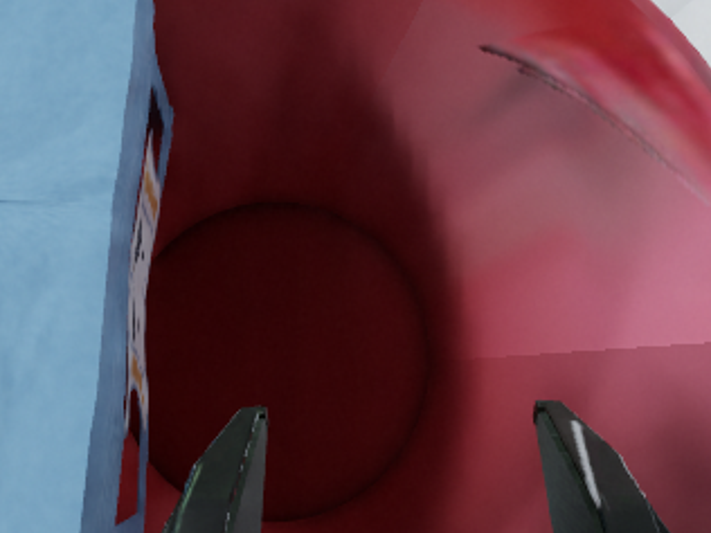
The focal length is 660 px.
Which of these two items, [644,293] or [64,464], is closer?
[64,464]

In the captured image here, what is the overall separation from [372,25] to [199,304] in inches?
9.44

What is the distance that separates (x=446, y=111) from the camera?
1.209 feet

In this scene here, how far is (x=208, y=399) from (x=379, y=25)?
0.897ft

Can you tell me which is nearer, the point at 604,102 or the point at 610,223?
the point at 604,102

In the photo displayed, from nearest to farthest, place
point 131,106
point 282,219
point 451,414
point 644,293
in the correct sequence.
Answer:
point 131,106, point 644,293, point 451,414, point 282,219

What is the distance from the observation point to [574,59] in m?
0.30

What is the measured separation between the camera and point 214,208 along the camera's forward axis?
47.8cm

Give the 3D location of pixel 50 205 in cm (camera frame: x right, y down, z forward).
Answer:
(-8.1, -1.7, 17.6)

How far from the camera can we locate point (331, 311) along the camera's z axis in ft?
1.62

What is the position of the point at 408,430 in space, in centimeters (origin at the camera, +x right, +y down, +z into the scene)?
(3.9, 11.6, 48.8)

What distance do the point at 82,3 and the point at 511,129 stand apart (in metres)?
0.23

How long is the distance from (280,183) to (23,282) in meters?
0.31

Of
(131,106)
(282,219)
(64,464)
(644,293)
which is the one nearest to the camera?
(64,464)

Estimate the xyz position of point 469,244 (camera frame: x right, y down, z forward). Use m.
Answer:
(0.076, -0.017, 0.435)

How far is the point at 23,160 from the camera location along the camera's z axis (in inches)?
6.97

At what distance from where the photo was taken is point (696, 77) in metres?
0.26

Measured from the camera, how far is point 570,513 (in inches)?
4.21

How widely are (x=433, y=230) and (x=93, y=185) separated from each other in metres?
0.31

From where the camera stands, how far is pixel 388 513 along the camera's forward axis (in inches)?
16.28

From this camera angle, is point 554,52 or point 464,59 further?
point 464,59

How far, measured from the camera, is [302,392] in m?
0.47

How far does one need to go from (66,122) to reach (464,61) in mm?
215
